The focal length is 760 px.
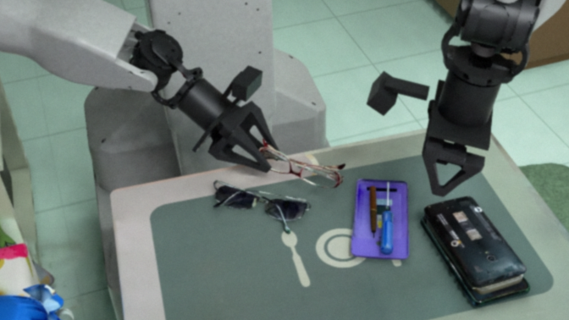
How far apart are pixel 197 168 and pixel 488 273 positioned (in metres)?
0.60

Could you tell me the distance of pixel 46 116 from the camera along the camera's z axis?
215.7cm

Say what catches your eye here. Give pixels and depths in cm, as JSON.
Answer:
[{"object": "black disassembled smartphone", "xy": [481, 240], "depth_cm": 95.1}, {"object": "dark sunglasses", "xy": [295, 211], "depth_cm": 104.3}, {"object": "black phone", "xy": [475, 299], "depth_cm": 91.3}, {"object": "blue handled screwdriver", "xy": [389, 239], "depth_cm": 98.6}, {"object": "red framed eyeglasses", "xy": [328, 178], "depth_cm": 104.7}]

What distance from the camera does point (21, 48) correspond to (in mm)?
1055

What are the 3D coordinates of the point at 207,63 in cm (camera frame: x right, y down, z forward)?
(-12.1, -15.1, 121.5)

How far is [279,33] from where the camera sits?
246.2 centimetres

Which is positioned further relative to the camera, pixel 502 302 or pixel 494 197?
pixel 494 197

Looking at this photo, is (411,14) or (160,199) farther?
(411,14)

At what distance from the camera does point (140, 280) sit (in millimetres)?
966

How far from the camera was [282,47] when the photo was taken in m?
2.40

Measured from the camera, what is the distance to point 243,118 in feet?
3.49

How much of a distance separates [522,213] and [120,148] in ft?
2.59

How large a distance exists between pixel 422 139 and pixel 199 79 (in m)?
0.35

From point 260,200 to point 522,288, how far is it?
1.211 ft

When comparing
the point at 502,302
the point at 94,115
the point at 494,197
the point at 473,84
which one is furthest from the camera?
the point at 94,115

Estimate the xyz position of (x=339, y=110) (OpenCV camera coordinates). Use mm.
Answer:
(155, -138, 2145)

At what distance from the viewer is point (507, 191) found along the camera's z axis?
107.4 cm

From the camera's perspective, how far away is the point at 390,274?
0.96 metres
